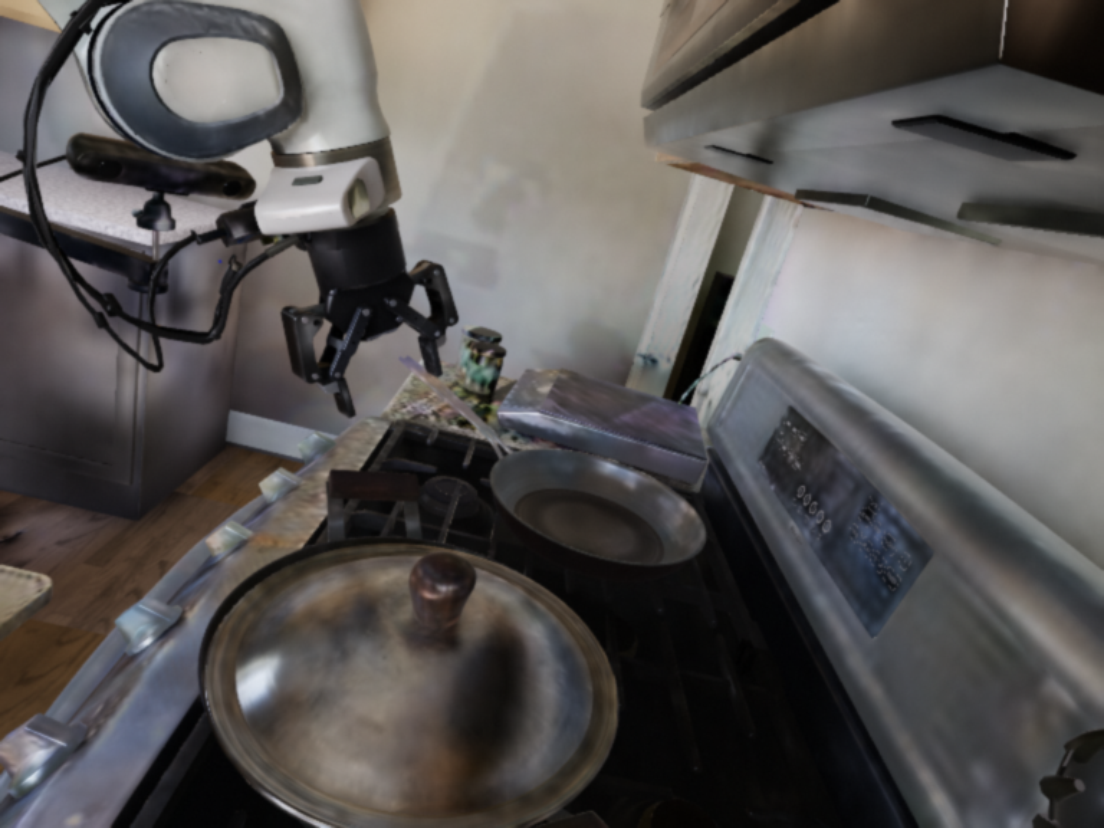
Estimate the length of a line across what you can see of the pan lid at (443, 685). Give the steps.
Actual size ≈ 26.4 cm
Edges: (203, 685), (616, 685)
Apparent size = 616 - 203 = 413 px
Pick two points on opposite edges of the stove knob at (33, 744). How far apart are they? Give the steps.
Actual size ≈ 3.6 cm
Edges: (17, 728), (56, 767)
Apparent size = √((56 - 17)² + (767 - 728)²) = 55 px
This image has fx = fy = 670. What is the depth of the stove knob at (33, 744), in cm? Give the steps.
Distance = focal length · actual size / apparent size = 670 · 3.6 / 55 = 43.9 cm
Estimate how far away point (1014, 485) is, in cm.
62.6
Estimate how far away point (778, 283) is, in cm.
135.1
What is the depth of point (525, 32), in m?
2.18
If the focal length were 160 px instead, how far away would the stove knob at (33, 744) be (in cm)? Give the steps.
Distance = focal length · actual size / apparent size = 160 · 3.6 / 55 = 10.5 cm
